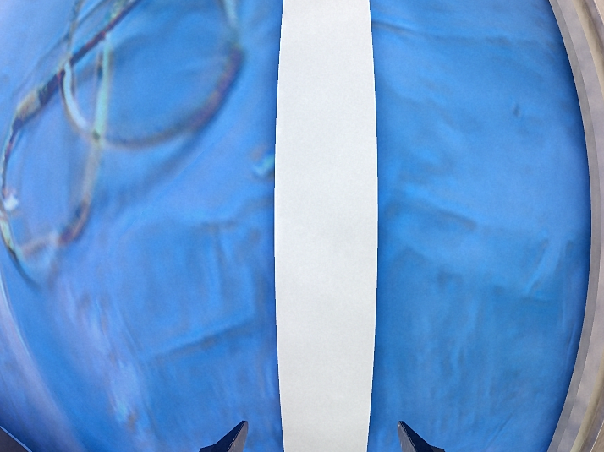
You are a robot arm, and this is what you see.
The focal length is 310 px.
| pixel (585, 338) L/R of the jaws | right |
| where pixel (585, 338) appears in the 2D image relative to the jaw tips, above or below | above |
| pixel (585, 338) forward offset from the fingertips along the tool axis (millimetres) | 6 |
